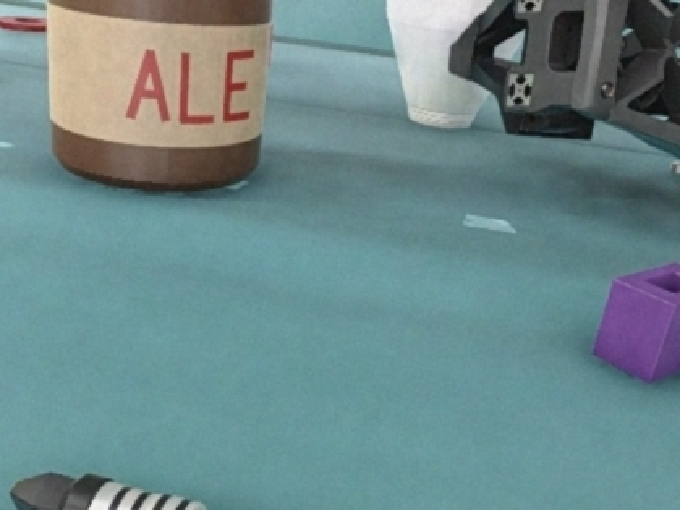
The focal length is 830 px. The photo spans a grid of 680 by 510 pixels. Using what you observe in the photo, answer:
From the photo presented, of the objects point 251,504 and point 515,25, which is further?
point 515,25

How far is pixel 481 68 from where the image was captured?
0.332 metres

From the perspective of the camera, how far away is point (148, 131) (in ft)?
0.873

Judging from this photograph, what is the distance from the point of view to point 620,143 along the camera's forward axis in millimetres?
443

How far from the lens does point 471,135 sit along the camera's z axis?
418 millimetres

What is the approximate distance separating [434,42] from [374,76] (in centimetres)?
15.8

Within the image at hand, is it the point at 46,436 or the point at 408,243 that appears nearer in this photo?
the point at 46,436

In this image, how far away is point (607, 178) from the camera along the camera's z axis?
367 mm

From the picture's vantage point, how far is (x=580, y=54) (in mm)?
265

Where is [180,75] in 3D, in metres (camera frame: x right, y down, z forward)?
(-0.050, -0.056, 0.262)

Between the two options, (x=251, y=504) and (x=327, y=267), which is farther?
(x=327, y=267)

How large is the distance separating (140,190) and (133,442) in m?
0.146

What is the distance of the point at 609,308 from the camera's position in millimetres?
195

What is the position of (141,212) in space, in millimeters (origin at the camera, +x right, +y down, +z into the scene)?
(-62, -13, 257)

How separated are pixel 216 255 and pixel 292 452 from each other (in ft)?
0.313

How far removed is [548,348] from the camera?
0.662 ft

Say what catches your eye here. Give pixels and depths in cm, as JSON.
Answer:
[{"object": "purple block", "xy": [643, 339], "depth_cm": 18.9}]

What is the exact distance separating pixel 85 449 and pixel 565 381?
0.349 ft
